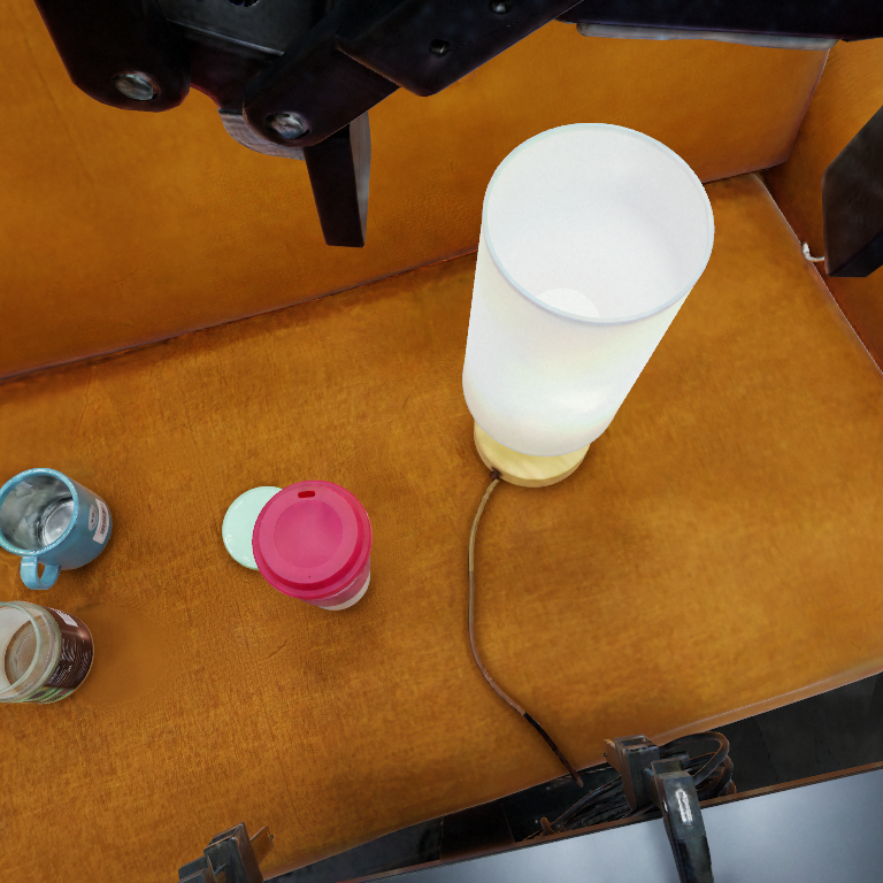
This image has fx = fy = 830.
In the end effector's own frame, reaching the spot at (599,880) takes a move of 2.8 inches to the right, 8.7 inches down and 13.8 inches forward.
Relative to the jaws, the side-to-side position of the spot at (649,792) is 4.4 inches to the right.
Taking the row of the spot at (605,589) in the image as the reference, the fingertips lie above it.
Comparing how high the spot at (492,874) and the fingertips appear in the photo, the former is lower.
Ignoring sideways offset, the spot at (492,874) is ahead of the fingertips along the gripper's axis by 13.9 inches.
